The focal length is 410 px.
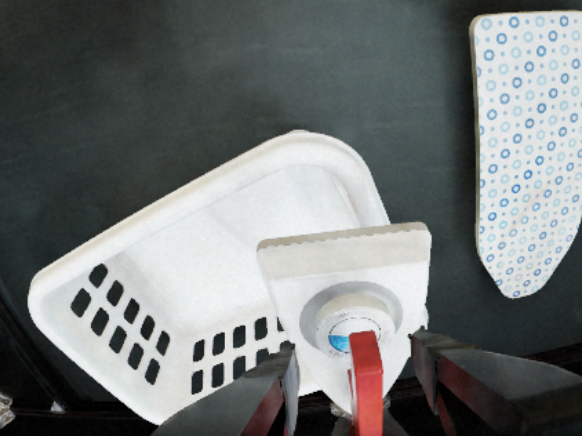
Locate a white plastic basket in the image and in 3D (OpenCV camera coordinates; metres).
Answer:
(228, 214), at (-0.054, -0.003, 0.354)

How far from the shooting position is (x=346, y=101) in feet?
1.015

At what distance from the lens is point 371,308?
0.531ft

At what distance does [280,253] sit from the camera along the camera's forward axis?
0.580ft

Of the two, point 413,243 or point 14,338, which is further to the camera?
point 14,338

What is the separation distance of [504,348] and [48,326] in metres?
0.515

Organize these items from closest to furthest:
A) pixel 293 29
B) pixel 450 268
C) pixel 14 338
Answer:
1. pixel 293 29
2. pixel 450 268
3. pixel 14 338

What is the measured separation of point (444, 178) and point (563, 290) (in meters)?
0.240

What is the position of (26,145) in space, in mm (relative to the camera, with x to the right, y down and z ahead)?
(-242, -71, 320)

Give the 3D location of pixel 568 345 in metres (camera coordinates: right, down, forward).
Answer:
(0.397, 0.177, 0.471)

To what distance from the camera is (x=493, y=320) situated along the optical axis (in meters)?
0.437

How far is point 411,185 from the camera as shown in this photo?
0.347 m

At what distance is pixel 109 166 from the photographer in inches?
13.17

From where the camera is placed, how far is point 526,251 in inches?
13.39

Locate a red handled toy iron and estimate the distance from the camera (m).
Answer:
(341,291), 0.169 m

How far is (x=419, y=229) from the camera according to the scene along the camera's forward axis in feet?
0.580

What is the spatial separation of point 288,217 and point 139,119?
15.2 centimetres

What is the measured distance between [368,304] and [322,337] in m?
0.026

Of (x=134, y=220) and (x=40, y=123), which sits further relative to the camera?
(x=40, y=123)
